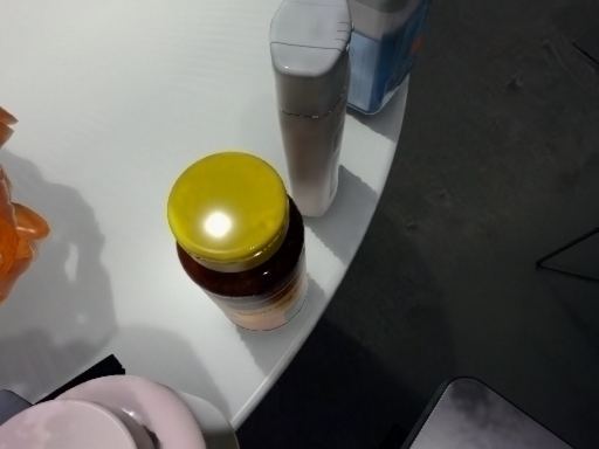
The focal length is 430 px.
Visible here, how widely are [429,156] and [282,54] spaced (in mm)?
1412

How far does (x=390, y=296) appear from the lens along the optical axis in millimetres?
1297

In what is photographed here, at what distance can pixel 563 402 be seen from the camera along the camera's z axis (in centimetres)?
116.2

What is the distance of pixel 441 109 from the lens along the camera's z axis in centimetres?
154.5

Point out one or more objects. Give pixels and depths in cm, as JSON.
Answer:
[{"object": "shampoo bottle", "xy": [312, 146], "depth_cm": 18.6}]

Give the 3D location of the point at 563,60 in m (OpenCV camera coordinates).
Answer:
(0.988, -0.616, 1.600)

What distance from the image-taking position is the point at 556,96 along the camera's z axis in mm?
1540

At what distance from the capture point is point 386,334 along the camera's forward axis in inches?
49.39

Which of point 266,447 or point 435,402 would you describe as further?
point 266,447

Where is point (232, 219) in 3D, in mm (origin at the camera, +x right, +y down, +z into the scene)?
(-22, -2, 137)

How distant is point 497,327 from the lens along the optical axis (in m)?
1.246

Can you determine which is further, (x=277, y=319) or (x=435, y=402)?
(x=435, y=402)

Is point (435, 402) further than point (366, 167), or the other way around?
point (435, 402)

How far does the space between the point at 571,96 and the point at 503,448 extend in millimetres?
1619

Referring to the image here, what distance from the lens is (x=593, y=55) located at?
1.581 meters

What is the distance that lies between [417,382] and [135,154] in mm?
1133

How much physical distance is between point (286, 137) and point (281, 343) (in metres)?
0.109

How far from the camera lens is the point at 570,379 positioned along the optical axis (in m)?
1.183
